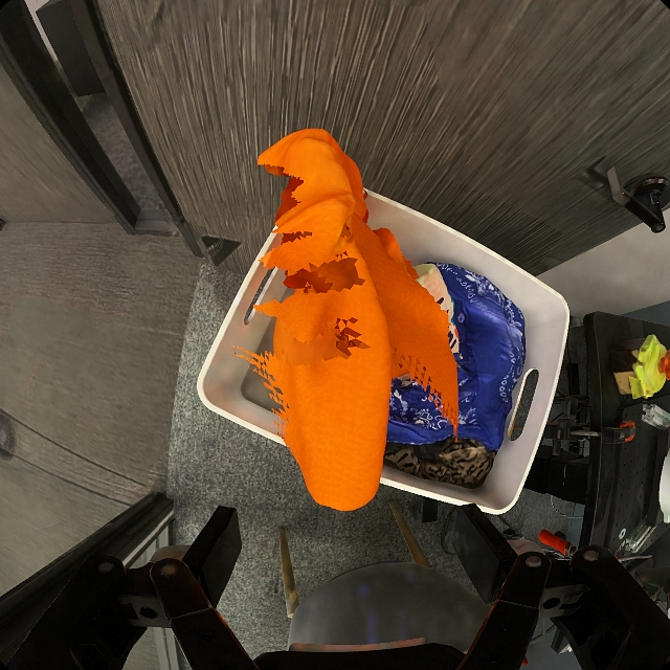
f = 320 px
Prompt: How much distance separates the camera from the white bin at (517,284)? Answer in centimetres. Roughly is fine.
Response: 38 centimetres

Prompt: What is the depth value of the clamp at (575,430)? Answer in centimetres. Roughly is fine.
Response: 37 centimetres

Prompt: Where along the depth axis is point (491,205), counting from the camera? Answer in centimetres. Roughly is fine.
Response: 51 centimetres

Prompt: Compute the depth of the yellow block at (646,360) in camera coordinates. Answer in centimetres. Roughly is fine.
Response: 30 centimetres

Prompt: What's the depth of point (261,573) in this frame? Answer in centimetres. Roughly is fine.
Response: 96 centimetres

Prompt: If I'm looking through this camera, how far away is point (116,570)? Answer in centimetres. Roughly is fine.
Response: 6 centimetres

